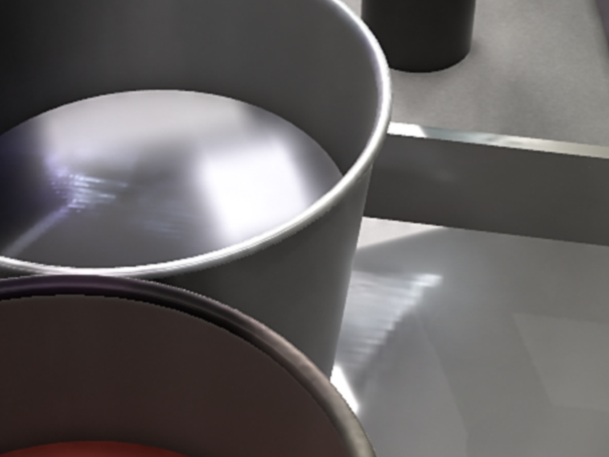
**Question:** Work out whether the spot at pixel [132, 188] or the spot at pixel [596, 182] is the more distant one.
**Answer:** spot at pixel [596, 182]

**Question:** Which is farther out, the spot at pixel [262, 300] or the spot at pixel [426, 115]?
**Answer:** spot at pixel [426, 115]

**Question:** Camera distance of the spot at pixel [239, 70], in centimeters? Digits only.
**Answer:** 52.7

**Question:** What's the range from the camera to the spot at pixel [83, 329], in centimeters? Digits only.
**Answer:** 37.8

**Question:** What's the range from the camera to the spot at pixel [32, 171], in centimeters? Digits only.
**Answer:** 50.5

